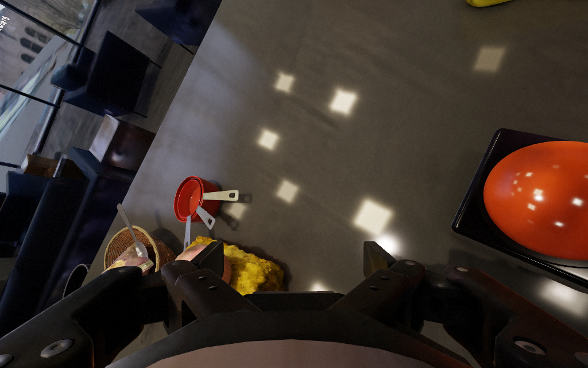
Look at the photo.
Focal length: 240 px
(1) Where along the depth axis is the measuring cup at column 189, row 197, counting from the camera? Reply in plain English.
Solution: The distance between the lens and the measuring cup at column 189, row 197 is 51 cm.
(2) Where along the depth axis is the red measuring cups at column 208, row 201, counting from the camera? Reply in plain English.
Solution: The distance between the lens and the red measuring cups at column 208, row 201 is 46 cm.
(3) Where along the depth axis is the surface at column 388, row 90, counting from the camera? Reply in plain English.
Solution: The distance between the lens and the surface at column 388, row 90 is 35 cm.
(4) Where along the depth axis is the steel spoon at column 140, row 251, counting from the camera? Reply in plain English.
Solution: The distance between the lens and the steel spoon at column 140, row 251 is 51 cm.
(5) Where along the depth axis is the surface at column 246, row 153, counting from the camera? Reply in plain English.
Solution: The distance between the lens and the surface at column 246, row 153 is 48 cm.
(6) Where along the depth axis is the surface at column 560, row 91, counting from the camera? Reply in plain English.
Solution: The distance between the lens and the surface at column 560, row 91 is 25 cm.
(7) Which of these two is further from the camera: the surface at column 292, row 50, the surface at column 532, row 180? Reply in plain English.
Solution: In this photo, of the surface at column 292, row 50 and the surface at column 532, row 180, the more distant one is the surface at column 292, row 50.
